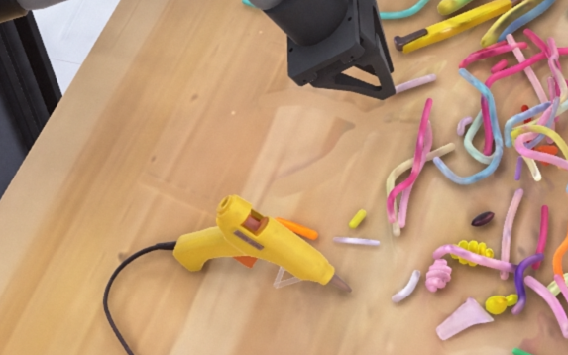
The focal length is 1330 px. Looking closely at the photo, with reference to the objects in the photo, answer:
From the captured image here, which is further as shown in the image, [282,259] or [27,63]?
[27,63]

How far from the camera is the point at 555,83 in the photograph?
3.911ft

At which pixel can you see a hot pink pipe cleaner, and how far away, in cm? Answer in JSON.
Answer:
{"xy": [420, 148], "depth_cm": 116.6}

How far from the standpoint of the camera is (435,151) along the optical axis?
1.17 meters

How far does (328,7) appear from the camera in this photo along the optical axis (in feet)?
3.39

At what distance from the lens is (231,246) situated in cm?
107.7

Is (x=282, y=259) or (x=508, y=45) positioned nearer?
(x=282, y=259)

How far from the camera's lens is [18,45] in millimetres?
1543

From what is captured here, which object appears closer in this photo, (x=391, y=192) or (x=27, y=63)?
(x=391, y=192)

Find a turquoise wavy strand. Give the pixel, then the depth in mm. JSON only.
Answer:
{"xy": [404, 13], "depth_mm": 1281}

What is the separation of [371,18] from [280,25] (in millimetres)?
77

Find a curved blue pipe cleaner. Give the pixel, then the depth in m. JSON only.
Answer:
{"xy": [494, 119], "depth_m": 1.180}

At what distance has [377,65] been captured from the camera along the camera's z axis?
1.07 meters

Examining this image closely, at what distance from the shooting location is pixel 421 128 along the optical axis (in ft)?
3.85

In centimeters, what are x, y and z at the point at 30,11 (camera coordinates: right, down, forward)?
(-29.5, -19.3, 155.4)

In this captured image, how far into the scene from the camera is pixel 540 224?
1.11 meters

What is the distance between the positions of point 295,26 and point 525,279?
0.28 m

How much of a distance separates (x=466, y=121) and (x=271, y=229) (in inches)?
9.46

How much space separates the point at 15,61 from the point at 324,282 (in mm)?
646

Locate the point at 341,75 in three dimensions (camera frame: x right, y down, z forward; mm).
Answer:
(48, -84, 1097)
